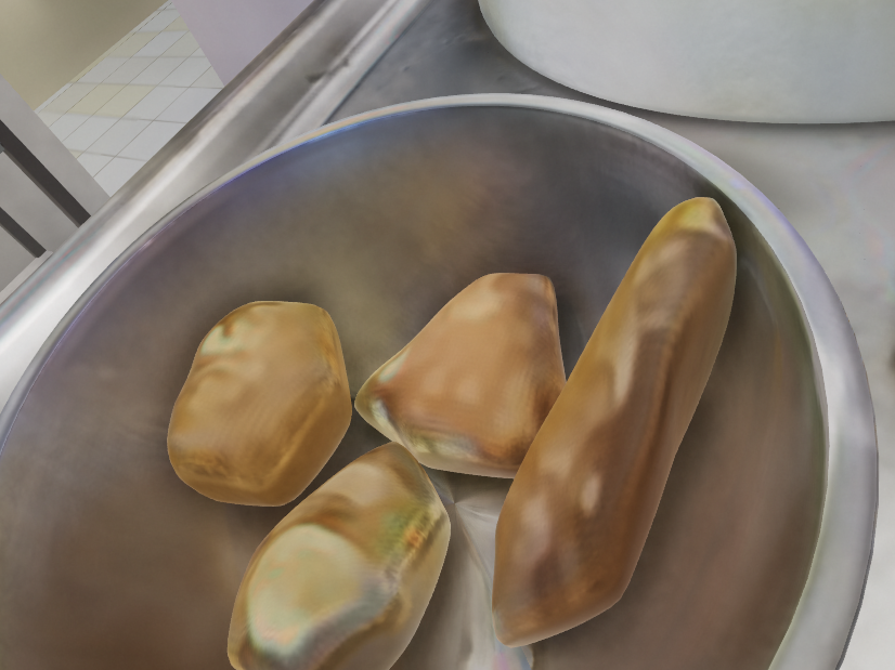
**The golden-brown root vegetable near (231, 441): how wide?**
Around 0.046 m across.

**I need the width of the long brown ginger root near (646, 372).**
About 0.026 m across.

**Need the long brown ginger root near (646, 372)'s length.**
Maybe 0.095 m.

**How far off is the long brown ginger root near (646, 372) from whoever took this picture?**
That's 0.119 m.

